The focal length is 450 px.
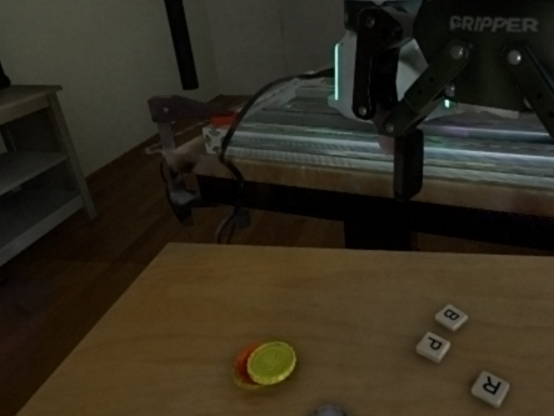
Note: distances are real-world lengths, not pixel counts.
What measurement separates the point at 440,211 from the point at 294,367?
0.929 ft

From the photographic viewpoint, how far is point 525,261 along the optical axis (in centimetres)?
38.4

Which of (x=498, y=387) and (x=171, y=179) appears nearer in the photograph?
(x=498, y=387)

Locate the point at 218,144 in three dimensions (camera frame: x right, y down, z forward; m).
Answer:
(-0.070, -0.092, 0.644)

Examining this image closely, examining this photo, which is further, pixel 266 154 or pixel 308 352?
pixel 266 154

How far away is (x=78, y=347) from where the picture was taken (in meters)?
0.391

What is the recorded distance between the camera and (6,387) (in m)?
1.444

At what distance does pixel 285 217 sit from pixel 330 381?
1.730 metres

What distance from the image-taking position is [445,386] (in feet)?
0.970

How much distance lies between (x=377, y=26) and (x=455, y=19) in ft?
0.135

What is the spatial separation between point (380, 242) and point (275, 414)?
1.130 ft

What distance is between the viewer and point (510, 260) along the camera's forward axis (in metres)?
0.390

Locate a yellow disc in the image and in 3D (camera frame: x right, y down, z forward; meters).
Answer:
(266, 370), at (0.000, 0.105, 0.319)

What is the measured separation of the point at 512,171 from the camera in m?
0.459

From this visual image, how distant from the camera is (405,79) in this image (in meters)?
0.492

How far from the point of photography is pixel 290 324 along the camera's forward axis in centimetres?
37.1

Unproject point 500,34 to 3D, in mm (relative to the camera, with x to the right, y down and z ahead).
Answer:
(94, -73, 166)

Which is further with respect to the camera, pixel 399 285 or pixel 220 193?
pixel 220 193
